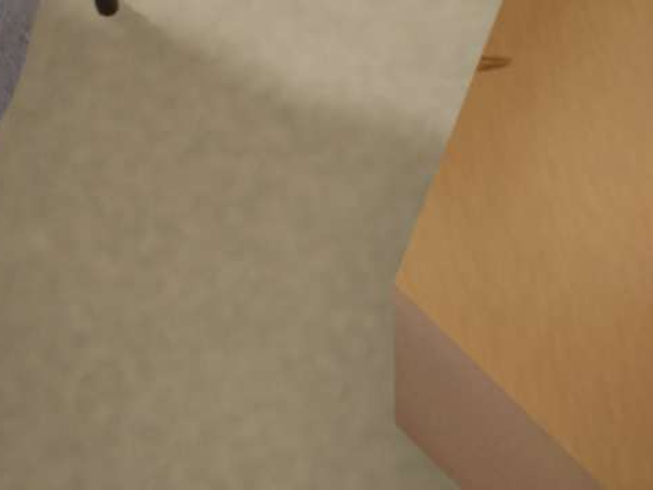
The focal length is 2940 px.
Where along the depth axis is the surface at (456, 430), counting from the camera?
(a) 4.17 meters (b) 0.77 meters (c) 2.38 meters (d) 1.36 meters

(c)

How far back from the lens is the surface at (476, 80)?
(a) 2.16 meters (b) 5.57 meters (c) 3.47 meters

(a)

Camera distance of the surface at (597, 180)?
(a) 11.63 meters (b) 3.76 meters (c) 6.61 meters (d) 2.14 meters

(d)

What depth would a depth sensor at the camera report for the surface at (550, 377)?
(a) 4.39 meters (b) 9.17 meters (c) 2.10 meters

(c)

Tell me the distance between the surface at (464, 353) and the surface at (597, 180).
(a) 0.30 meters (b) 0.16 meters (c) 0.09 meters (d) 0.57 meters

(b)

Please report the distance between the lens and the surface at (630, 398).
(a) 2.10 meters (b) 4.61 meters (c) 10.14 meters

(a)

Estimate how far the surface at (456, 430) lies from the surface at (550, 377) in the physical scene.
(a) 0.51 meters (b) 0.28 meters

(b)

